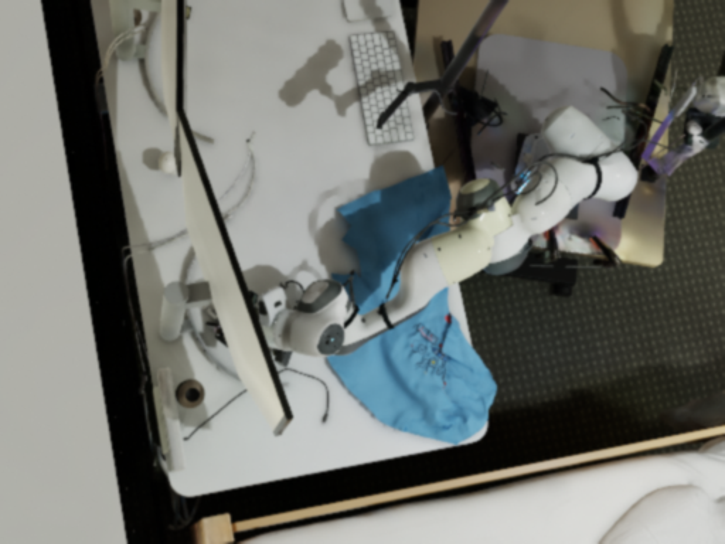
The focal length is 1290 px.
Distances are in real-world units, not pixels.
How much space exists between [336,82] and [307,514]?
1.016m

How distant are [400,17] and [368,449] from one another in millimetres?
1046

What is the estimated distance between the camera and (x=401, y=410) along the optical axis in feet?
9.557

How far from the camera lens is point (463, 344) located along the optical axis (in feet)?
9.718

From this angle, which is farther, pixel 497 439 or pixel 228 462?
pixel 497 439

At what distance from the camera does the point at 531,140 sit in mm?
3276

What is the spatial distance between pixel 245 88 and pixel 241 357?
2.756ft

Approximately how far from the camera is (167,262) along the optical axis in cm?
291.5

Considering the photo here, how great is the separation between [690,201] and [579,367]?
2.209 feet

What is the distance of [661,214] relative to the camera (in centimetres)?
333.6

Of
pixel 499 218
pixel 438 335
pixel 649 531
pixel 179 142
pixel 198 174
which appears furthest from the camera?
pixel 649 531

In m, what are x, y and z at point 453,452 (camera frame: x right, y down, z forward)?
(0.274, 0.542, 3.869)

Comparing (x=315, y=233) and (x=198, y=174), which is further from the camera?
(x=315, y=233)

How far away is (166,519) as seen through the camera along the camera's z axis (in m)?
3.695

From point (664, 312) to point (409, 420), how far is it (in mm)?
1457

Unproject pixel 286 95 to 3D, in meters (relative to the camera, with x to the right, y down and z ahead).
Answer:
(-0.179, -0.416, 3.044)

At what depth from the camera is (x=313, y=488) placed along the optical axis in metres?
3.780

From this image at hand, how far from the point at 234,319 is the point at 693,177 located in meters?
2.232

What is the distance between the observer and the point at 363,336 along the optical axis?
9.154ft

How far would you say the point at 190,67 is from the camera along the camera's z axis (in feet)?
9.910

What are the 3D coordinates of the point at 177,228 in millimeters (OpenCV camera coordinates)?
(-421, -98, 2935)

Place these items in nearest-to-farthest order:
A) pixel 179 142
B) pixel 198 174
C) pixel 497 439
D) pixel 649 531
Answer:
pixel 198 174, pixel 179 142, pixel 649 531, pixel 497 439

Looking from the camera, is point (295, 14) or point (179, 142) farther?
point (295, 14)
